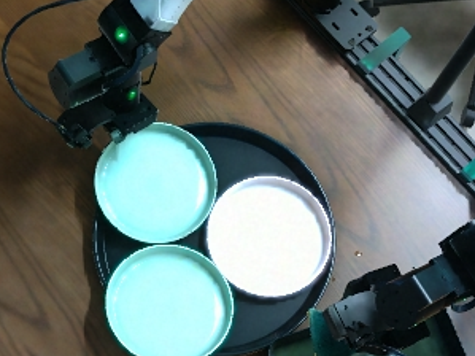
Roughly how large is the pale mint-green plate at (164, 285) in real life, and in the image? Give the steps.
True size ≈ 18.4 cm
Edges: (124, 260), (214, 350)
Size in pixels = √((214 − 124)² + (350 − 260)²) = 127 px
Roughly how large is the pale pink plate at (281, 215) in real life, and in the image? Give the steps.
True size ≈ 18.5 cm
Edges: (206, 236), (330, 236)
Size in pixels = 330 − 206 = 124 px
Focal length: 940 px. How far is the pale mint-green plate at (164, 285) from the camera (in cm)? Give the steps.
Distance from the camera = focal length × true size ÷ size in pixels = 940 × 18.4 ÷ 127 = 136.2 cm
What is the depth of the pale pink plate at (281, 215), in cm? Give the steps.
Distance from the camera = focal length × true size ÷ size in pixels = 940 × 18.5 ÷ 124 = 140.2 cm
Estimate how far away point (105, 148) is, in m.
1.415
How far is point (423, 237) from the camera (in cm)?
143.5
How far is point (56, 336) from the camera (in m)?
1.379
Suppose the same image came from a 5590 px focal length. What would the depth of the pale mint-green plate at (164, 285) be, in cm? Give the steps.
Distance from the camera = focal length × true size ÷ size in pixels = 5590 × 18.4 ÷ 127 = 809.9 cm
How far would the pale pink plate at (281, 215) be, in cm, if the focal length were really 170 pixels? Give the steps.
Distance from the camera = focal length × true size ÷ size in pixels = 170 × 18.5 ÷ 124 = 25.4 cm
